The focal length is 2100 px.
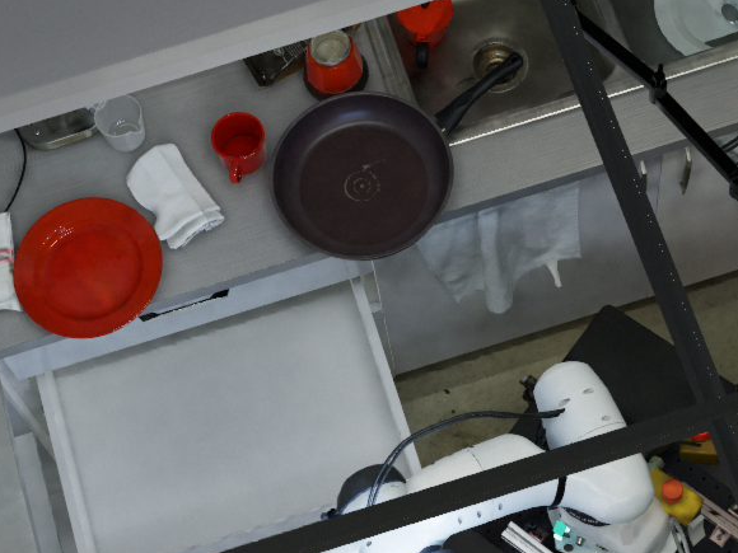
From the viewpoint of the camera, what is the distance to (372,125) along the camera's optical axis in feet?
11.928

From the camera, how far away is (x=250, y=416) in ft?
12.680

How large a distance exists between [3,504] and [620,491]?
1041mm

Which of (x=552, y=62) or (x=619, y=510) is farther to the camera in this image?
(x=552, y=62)

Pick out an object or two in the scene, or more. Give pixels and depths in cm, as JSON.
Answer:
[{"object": "dark frying pan", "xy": [367, 176], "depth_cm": 360.0}, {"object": "red plate", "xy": [68, 289], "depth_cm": 357.2}]

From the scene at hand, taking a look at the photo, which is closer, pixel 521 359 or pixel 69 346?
pixel 69 346

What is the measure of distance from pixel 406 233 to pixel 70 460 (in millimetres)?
772

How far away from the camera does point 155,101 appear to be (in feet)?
12.118

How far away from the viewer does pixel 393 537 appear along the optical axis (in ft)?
10.001

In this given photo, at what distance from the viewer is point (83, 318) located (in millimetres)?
3544

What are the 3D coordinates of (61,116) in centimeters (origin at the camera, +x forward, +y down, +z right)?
(366.7, -28.2, -54.1)

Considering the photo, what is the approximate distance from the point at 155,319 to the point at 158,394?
0.985 feet

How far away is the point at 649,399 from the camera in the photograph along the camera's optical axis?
3543 millimetres

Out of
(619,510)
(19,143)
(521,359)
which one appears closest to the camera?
(619,510)

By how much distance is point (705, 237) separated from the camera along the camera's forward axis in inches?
162.86

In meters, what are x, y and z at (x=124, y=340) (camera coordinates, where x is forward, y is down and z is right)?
(3.745, 0.113, -0.437)

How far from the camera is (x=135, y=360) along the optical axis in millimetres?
3923

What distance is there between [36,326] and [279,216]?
1.488 feet
